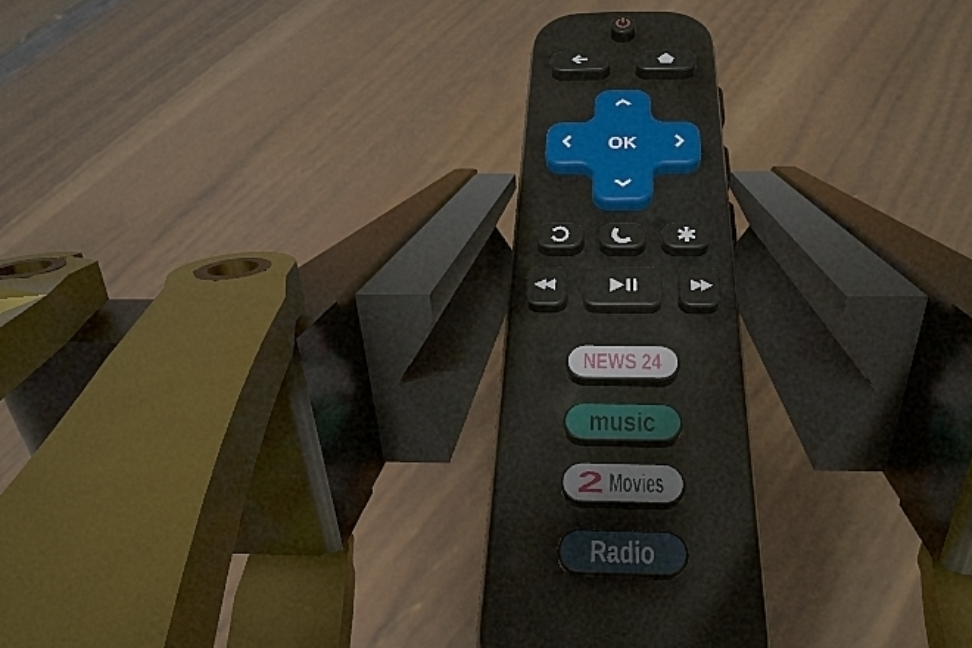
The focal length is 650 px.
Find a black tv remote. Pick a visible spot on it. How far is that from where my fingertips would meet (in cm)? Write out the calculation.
Where the fingertips would meet: at (621, 223), depth ≈ 12.8 cm
Black tv remote: at (611, 146), depth ≈ 12.3 cm
Ahead = object depth − fingertip depth = 12.3 − 12.8 = -0.5 cm
Right of the fingertips ≈ -0.2 cm
Down from the fingertips ≈ -1.3 cm
Distance = √(ahead² + right² + down²) = √((-0.5)² + (-0.2)² + (-1.3)²) = 1.4 cm
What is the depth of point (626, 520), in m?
0.094
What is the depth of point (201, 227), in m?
0.218
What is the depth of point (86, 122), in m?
0.242
